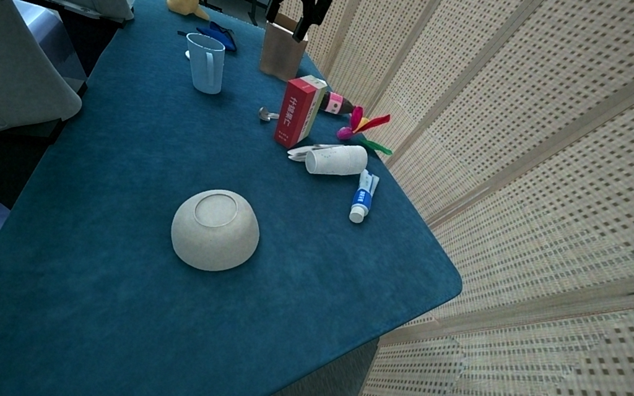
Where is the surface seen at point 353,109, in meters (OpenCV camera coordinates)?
(0.133, -0.327, 0.724)

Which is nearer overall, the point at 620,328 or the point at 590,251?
the point at 620,328

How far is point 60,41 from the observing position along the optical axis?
452 mm

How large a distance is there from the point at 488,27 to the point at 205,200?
4.378 feet

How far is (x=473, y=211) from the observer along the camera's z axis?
876 millimetres

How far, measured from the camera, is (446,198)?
1.013 metres

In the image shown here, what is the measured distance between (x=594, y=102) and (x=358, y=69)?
3.935ft

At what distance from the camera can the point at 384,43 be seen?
4.270 ft

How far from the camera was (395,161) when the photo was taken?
1311 millimetres

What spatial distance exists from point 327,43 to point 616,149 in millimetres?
1575

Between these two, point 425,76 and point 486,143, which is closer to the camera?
point 486,143

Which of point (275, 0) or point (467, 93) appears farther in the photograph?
point (467, 93)

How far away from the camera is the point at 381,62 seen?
4.460 ft

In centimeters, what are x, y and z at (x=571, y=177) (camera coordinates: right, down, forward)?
(78.5, -6.4, 60.8)

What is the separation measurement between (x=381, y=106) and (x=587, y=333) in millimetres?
1403

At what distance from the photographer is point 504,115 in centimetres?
81.5

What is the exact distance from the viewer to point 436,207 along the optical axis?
3.471 ft
